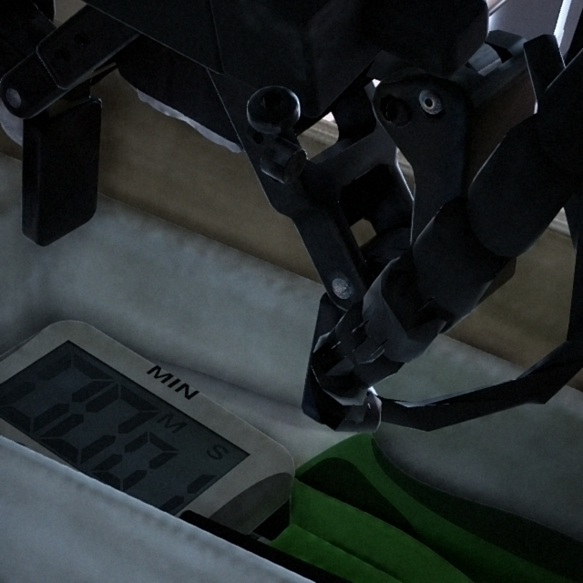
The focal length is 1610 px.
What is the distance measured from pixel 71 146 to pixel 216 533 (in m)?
0.111

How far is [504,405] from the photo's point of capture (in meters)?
0.210

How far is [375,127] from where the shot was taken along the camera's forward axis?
0.353 m

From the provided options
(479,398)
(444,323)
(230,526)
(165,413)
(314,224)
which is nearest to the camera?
(444,323)

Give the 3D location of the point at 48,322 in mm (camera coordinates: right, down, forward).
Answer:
(-69, 9, 459)

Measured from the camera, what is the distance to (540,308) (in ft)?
1.320

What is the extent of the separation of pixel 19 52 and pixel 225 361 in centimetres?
10.4

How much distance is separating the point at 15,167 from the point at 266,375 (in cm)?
9.1

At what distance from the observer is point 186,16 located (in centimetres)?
21.8

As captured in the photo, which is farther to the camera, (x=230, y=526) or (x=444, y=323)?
(x=230, y=526)

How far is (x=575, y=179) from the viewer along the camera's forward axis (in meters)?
0.152

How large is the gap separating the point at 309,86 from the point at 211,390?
0.237m

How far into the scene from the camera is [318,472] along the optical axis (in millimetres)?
417

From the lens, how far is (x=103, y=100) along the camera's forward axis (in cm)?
42.8

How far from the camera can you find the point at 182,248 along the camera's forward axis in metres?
0.431

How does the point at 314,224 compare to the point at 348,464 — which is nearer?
the point at 314,224

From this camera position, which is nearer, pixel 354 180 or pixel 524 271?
pixel 354 180

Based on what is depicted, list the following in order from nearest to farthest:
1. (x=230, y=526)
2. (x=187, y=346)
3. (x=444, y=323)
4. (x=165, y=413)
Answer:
(x=444, y=323) → (x=230, y=526) → (x=165, y=413) → (x=187, y=346)

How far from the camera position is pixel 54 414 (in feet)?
1.343

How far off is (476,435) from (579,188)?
0.711 ft

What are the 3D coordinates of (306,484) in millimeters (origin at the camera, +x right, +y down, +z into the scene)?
(4, 50, 415)

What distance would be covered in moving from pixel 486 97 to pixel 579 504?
0.475 ft

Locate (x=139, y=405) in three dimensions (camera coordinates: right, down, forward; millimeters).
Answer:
(-39, 30, 415)
